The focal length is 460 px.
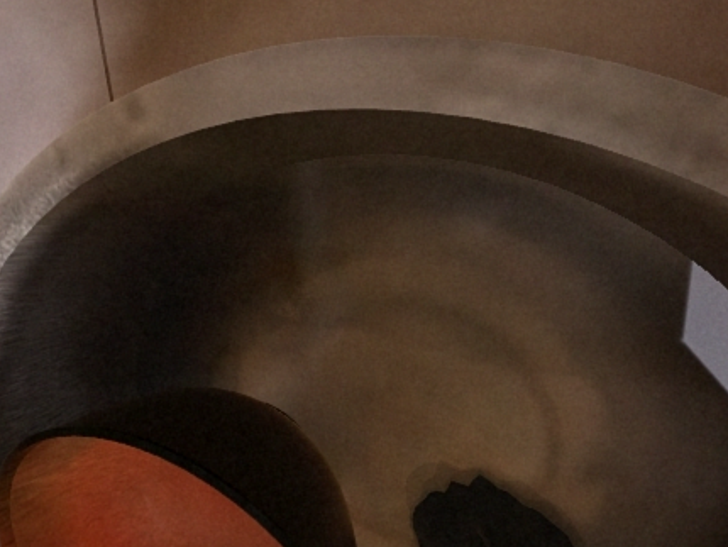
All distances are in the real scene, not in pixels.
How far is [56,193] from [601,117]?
0.142 m

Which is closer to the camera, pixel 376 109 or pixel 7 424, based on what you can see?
pixel 376 109

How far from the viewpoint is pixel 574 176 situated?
12.5 cm

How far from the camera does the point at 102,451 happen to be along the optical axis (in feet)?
0.522

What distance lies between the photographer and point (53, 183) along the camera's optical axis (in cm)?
12.5

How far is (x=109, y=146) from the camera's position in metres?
0.117

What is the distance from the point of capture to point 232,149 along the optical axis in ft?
0.435

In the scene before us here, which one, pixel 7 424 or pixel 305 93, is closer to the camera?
pixel 305 93

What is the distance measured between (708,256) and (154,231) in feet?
0.615

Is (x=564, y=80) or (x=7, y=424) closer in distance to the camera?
(x=564, y=80)

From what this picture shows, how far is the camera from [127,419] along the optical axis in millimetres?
119

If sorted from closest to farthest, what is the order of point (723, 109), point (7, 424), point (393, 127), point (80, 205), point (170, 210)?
1. point (723, 109)
2. point (393, 127)
3. point (80, 205)
4. point (170, 210)
5. point (7, 424)

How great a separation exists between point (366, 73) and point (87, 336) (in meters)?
0.187

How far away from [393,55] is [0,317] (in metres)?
0.170

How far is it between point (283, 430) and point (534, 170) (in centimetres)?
10.7

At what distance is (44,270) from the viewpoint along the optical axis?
15.9 centimetres

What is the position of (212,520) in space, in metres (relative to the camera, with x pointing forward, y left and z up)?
(0.181, 0.060, -0.092)

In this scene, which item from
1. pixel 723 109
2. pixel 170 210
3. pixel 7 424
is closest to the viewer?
pixel 723 109

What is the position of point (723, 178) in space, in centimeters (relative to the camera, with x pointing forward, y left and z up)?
(8.9, -6.5, 1.9)

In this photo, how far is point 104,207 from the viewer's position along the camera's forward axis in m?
0.145

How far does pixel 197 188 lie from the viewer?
0.532 feet

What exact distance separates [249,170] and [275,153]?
20 mm

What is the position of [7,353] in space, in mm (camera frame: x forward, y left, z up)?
(177, 145, -30)
